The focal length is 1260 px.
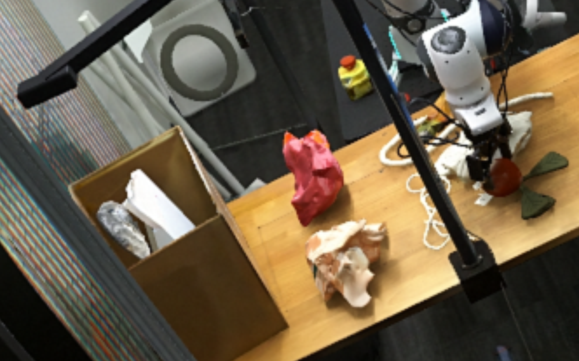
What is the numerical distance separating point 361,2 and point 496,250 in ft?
4.48

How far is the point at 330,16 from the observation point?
3628 mm

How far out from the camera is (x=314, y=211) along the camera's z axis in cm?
269.2

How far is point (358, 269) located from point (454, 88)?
40.2cm

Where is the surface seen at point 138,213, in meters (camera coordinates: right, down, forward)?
(-0.292, 0.064, 2.445)

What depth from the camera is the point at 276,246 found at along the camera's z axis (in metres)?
2.73

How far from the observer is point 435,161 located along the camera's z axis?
107.10 inches

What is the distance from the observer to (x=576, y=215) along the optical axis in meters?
2.41

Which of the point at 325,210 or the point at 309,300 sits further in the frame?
the point at 325,210

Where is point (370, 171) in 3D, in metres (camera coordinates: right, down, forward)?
(0.180, -0.019, 2.790)

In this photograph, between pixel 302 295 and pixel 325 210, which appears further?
pixel 325 210

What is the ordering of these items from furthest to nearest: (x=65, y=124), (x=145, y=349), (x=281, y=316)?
(x=65, y=124) → (x=145, y=349) → (x=281, y=316)

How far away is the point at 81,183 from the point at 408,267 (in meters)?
0.72

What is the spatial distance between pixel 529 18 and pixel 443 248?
30.32 inches

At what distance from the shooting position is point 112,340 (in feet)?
9.97

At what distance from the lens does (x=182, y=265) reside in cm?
236.8

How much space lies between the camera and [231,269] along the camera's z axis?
2.41m

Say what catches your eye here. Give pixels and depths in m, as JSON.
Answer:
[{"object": "radish plush toy", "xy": [534, 206], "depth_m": 2.443}, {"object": "packing material", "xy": [173, 220], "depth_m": 2.586}, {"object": "pink cloth", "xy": [306, 166], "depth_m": 2.712}, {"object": "crumpled cloth", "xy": [353, 253], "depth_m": 2.454}]
